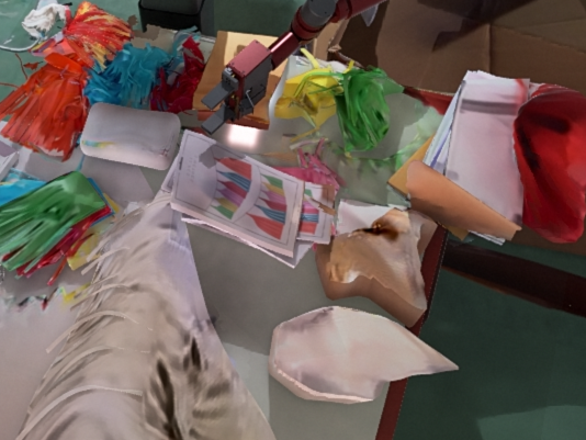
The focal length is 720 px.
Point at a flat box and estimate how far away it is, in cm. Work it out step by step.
Position in the image: (273, 214)
Endpoints: (175, 166), (299, 219)
Size in the image = √((299 − 175)² + (219 − 166)²) = 135 px
Physical size ≈ 25.5 cm
Distance from the camera = focal length × physical size / size in the image = 720 × 25.5 / 135 = 136.0 cm
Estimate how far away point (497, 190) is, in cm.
139.9
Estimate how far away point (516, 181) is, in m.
1.403
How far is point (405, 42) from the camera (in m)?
2.035
